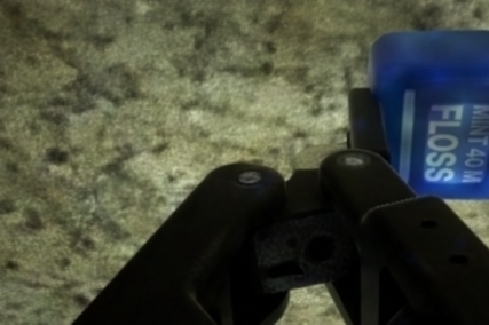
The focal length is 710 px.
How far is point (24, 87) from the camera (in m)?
0.237
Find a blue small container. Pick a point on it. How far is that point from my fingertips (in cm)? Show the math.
Where the fingertips would meet: pixel (473, 119), depth ≈ 17.5 cm
Blue small container: pixel (470, 120), depth ≈ 15.9 cm
Ahead = object depth − fingertip depth = 15.9 − 17.5 = -1.6 cm
Right of the fingertips ≈ -0.4 cm
Down from the fingertips ≈ 0.0 cm
Straight-line distance = √(ahead² + right² + down²) = √((-1.6)² + (-0.4)² + 0.0²) = 1.6 cm
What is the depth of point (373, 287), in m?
0.106
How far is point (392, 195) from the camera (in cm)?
11.5
